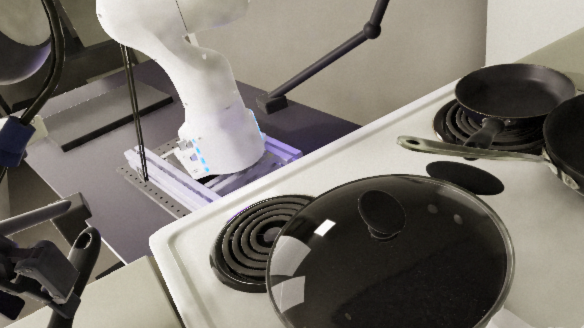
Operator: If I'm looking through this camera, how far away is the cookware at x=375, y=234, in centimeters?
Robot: 39.2 cm.
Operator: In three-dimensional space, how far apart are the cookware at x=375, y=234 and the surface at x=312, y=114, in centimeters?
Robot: 90.9 cm.
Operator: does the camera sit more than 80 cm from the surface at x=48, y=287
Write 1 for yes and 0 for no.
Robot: 0
